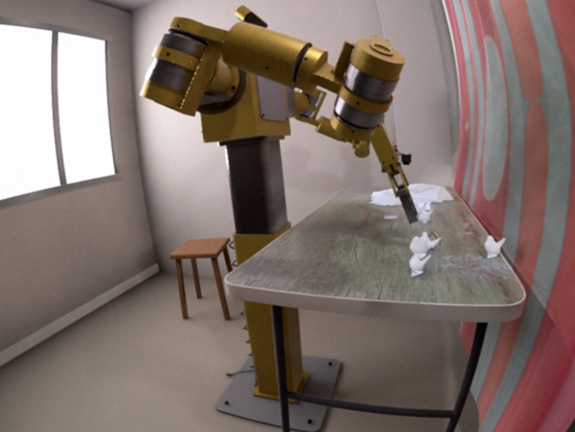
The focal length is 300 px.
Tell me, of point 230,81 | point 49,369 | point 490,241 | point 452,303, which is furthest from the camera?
point 49,369

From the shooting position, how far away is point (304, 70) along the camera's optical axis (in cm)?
40.2

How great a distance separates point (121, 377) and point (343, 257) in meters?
1.308

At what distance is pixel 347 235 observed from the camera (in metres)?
0.831

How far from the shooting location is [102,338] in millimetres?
1527

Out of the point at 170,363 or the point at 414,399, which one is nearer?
the point at 414,399

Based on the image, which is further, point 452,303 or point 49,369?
point 49,369

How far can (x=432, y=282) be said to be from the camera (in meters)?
0.502

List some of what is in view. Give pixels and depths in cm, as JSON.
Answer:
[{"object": "wooden stool", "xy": [210, 249], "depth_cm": 173.4}]

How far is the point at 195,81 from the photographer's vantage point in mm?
457

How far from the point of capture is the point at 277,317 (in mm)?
673

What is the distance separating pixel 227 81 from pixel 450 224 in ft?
2.419

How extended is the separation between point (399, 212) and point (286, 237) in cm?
43.0

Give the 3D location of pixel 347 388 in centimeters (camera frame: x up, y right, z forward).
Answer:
(-73.7, 26.7, 113.0)

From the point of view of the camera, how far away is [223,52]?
428 millimetres

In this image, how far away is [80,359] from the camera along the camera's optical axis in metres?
1.292

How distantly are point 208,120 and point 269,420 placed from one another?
1084 mm

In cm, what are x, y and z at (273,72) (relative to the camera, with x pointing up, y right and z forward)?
(21.7, -1.9, 42.0)
